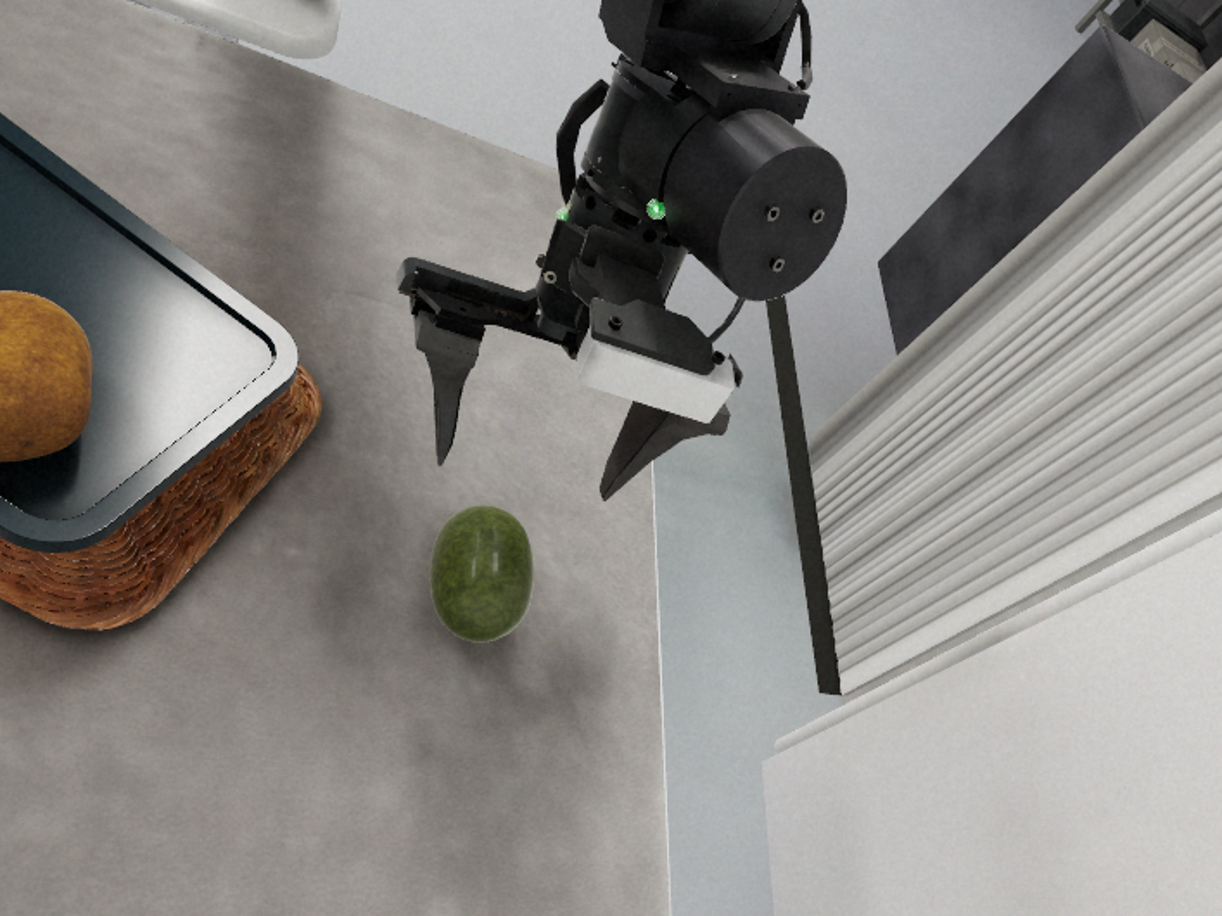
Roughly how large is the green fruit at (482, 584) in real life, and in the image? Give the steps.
Real size ≈ 8.0 cm
Endpoints: (482, 504), (482, 642)
Apparent size = 642 - 504 = 138 px
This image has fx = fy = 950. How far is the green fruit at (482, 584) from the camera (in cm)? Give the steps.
Depth = focal length · real size / apparent size = 950 · 8.0 / 138 = 55.1 cm
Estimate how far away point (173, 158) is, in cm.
58.6
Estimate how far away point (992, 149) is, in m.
2.025
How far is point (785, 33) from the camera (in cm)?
39.1
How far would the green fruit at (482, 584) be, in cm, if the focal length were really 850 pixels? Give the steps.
Depth = focal length · real size / apparent size = 850 · 8.0 / 138 = 49.3 cm
